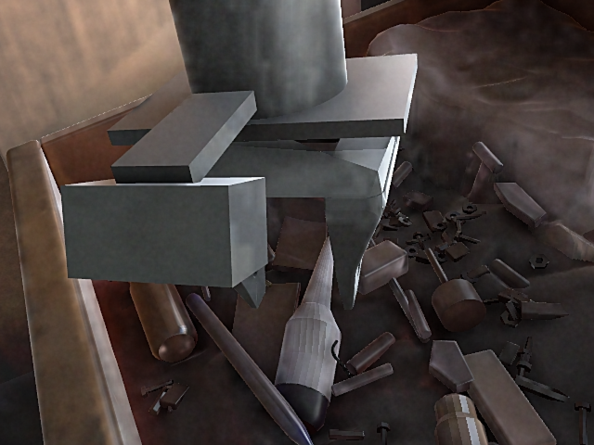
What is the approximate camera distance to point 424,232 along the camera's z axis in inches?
13.47

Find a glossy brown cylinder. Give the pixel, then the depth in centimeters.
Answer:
(171, 324), 29.1 centimeters

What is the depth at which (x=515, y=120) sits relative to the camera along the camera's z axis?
0.329 m

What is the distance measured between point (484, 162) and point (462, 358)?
0.130 metres

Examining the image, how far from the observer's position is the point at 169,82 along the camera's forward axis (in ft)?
0.756

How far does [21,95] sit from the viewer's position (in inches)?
18.07

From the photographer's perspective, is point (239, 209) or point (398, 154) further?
point (398, 154)

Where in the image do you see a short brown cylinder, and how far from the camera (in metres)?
(466,309), 0.253 metres

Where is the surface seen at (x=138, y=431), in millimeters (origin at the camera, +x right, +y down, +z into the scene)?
(-78, 103, 269)

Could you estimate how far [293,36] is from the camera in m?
0.169

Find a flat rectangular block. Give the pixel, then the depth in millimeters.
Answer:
[509,400], 216 millimeters

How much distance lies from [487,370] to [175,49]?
397 mm

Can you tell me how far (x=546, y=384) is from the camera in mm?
228

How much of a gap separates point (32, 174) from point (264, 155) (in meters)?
0.220

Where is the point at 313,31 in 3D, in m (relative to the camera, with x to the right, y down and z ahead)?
(0.005, -0.059, 0.172)

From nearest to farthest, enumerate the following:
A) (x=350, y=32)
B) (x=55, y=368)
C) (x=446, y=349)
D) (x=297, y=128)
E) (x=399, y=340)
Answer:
(x=297, y=128), (x=55, y=368), (x=446, y=349), (x=399, y=340), (x=350, y=32)

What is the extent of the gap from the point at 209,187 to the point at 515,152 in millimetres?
255

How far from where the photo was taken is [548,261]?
0.897 ft

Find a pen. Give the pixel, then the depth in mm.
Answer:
(277, 401), 233 mm

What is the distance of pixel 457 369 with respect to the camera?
23.0cm

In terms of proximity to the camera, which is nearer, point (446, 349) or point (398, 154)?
point (446, 349)
